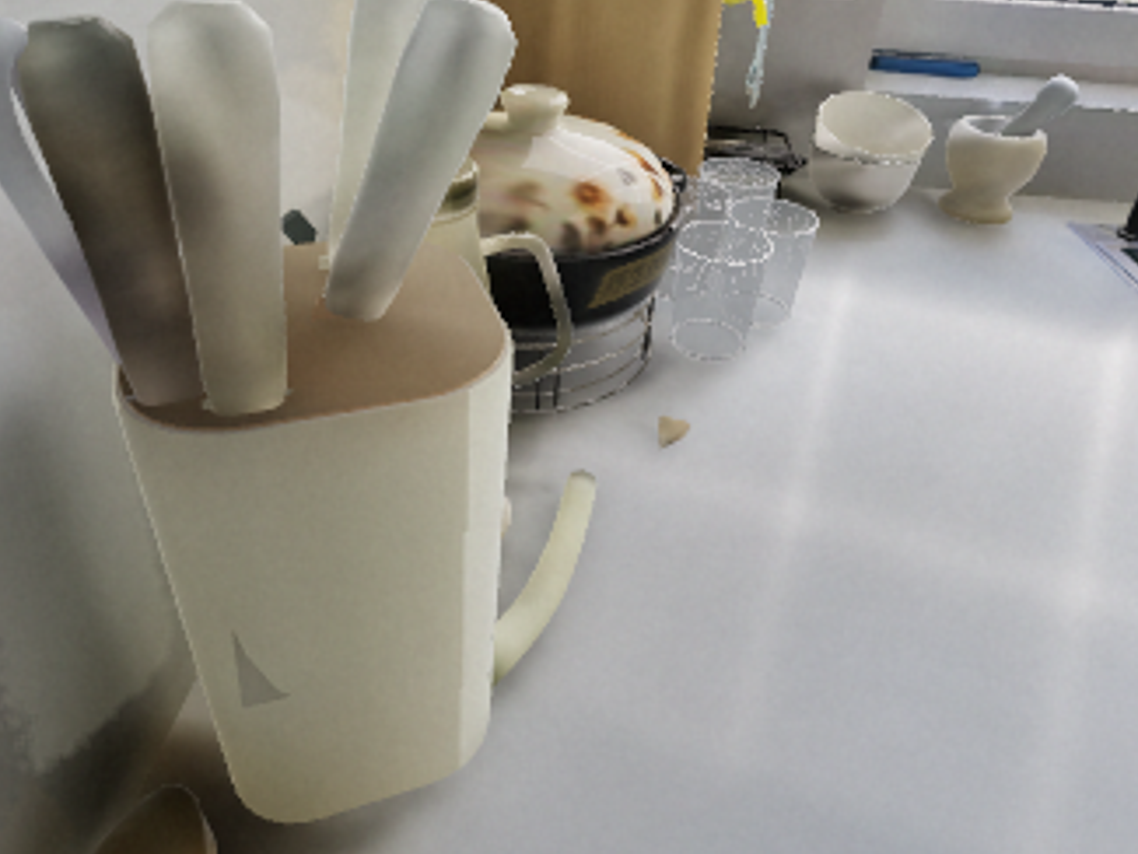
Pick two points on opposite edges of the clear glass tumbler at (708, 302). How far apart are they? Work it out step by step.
Actual size ≈ 11.8 cm
Opposite edges: (693, 356), (731, 224)
Size in pixels = √((731 − 693)² + (356 − 224)²) = 137 px
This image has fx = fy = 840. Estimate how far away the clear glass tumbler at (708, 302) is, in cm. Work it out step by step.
Depth = focal length × actual size ÷ size in pixels = 840 × 11.8 ÷ 137 = 72.4 cm
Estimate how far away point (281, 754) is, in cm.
33.7
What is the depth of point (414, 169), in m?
0.27
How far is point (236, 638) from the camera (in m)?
0.30
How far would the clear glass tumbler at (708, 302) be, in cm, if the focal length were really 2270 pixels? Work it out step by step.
Depth = focal length × actual size ÷ size in pixels = 2270 × 11.8 ÷ 137 = 195.5 cm
